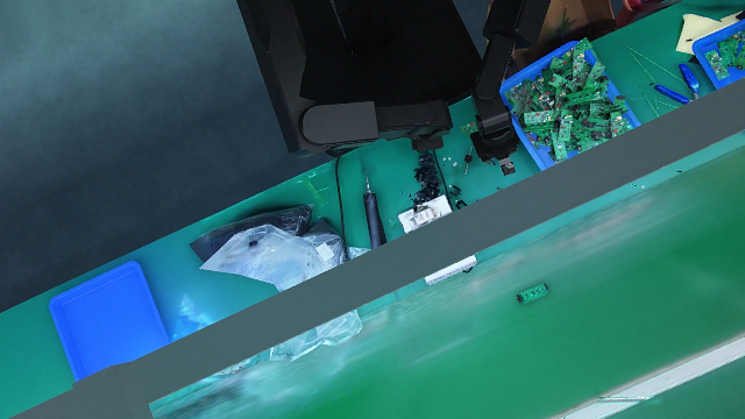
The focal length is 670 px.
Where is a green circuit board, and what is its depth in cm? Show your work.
Pixel: (580, 97)
Opposite edges: (563, 101), (595, 92)
Size in the image = sqrt((595 - 563)**2 + (101 - 92)**2) = 33 px
Actual size ~ 7.7 cm
Distance from the camera = focal length * actual size / size in the image = 670 * 7.7 / 33 = 156.3 cm
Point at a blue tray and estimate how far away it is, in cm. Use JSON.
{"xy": [724, 33], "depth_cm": 161.6}
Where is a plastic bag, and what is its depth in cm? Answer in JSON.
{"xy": [260, 244], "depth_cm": 160.1}
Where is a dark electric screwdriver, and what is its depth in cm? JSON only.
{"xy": [375, 224], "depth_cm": 164.3}
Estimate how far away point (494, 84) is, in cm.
145.2
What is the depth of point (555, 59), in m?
1.65
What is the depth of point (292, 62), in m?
1.29
